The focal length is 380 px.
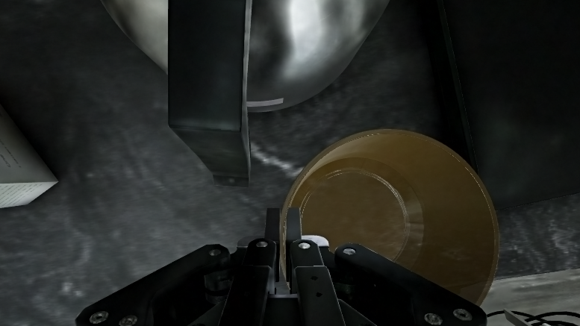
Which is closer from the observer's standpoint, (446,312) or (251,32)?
(446,312)

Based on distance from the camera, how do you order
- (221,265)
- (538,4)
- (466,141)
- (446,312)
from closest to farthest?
1. (446,312)
2. (221,265)
3. (466,141)
4. (538,4)

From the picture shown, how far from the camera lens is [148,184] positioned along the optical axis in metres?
0.27

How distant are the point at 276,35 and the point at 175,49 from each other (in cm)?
6.1

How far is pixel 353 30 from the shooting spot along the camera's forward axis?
18.3 cm

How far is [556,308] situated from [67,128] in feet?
4.59

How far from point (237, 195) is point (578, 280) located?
132.6 centimetres

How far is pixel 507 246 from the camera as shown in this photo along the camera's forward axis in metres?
0.28

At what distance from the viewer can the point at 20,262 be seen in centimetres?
26.6

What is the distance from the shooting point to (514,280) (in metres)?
1.16

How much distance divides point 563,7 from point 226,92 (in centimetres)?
27.9

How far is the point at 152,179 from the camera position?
0.892ft

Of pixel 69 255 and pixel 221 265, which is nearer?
pixel 221 265

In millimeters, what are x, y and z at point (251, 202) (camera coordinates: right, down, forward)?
(-28, 29, 275)

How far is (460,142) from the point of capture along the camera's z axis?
0.856 feet

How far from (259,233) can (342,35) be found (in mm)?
152

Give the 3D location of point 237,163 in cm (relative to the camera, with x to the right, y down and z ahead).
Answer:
(-2.5, 0.0, 17.9)

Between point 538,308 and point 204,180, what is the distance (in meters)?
1.28

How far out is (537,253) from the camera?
28.3cm

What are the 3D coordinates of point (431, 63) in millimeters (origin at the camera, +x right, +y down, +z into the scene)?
(102, -71, 278)

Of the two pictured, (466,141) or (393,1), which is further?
(393,1)

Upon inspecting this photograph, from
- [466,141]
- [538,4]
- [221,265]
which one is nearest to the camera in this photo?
[221,265]

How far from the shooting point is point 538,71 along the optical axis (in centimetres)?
27.4
